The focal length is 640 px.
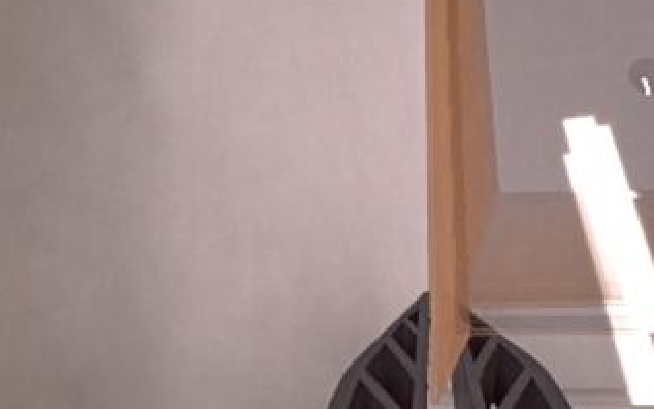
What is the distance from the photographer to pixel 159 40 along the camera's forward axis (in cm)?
24.7

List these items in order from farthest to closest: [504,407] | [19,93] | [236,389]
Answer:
[19,93]
[236,389]
[504,407]

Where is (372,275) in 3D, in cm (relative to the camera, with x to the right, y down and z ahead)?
(1.5, 2.3, 20.7)

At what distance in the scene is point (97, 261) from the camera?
0.22 metres

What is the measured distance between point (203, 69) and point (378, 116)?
0.07 meters

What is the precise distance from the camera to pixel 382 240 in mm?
210

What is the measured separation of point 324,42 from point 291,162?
49 millimetres

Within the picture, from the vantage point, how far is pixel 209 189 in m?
0.22

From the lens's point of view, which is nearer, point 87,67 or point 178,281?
point 178,281

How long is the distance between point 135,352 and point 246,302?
36 mm

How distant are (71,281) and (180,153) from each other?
0.174ft

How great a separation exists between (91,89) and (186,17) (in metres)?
0.04

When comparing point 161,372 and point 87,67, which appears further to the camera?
point 87,67

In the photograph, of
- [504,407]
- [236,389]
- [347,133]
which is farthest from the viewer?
[347,133]

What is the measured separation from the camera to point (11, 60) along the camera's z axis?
0.25m

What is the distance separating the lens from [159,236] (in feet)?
0.72

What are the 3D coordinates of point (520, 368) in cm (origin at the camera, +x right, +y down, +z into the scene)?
(3.7, 3.2, 12.3)

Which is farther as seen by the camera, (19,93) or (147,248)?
(19,93)

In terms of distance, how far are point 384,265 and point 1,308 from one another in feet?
0.40

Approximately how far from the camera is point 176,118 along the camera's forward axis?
235 mm

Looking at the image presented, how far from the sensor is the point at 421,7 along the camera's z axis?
0.24m

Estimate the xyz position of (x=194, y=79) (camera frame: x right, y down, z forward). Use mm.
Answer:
(-47, -46, 240)

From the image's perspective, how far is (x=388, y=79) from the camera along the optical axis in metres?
0.23
